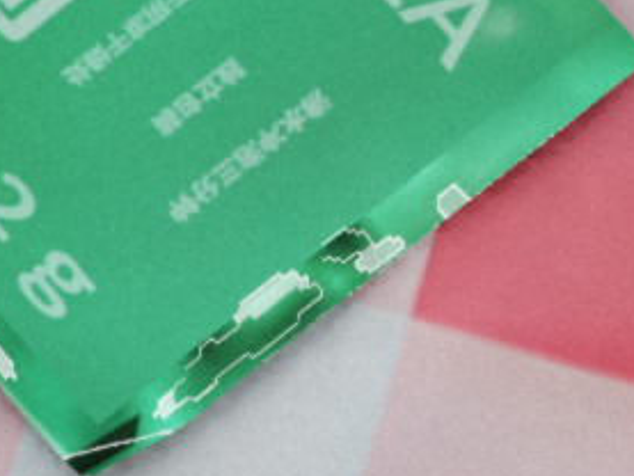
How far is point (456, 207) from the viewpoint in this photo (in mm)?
488

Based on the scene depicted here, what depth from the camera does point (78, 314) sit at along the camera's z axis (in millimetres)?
483

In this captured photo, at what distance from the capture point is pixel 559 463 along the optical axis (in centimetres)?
48.3

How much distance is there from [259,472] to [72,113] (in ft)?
0.162

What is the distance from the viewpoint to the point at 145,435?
0.480 metres

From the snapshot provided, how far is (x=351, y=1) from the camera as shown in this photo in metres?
0.491

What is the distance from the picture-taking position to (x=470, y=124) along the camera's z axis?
0.491 meters

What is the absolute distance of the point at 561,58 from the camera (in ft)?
1.617

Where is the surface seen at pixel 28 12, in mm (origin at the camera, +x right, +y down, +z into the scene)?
(-35, -28, 488)

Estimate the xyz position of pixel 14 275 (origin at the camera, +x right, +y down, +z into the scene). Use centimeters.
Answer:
(-3.7, 0.5, 48.4)

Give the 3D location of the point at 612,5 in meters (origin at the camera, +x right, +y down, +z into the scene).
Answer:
(0.037, -0.029, 0.498)

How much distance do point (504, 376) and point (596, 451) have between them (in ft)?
0.047

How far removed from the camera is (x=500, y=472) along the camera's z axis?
0.482 meters

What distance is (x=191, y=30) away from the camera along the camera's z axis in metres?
0.488

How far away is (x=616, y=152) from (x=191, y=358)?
59 millimetres
